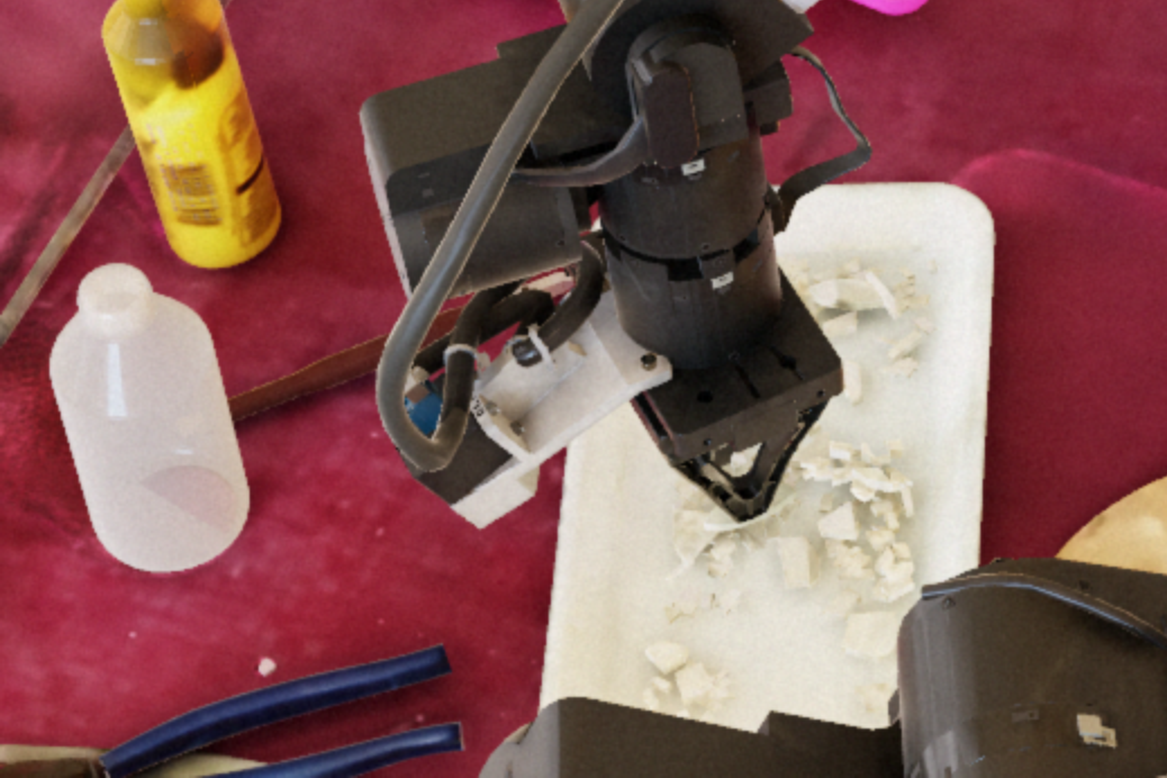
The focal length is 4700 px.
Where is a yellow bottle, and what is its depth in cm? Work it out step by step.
Location: (232, 176)
Edges: (137, 143), (251, 107)
Size in pixels = √((251 - 137)² + (143 - 107)²) = 120 px
Physical size ≈ 4.5 cm
Distance = focal length × physical size / size in pixels = 4700 × 4.5 / 120 = 176.2 cm
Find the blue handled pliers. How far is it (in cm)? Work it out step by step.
Location: (187, 729)
Edges: (99, 762), (445, 651)
Size in pixels = √((445 - 99)² + (762 - 651)²) = 363 px
Physical size ≈ 12.7 cm
Distance = focal length × physical size / size in pixels = 4700 × 12.7 / 363 = 164.4 cm
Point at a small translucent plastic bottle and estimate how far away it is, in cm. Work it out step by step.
Location: (169, 385)
Edges: (74, 456), (228, 415)
Size in pixels = √((228 - 74)² + (456 - 415)²) = 159 px
Physical size ≈ 5.7 cm
Distance = focal length × physical size / size in pixels = 4700 × 5.7 / 159 = 168.5 cm
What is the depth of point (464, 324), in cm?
158.8
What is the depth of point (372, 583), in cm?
171.1
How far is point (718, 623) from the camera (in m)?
1.677
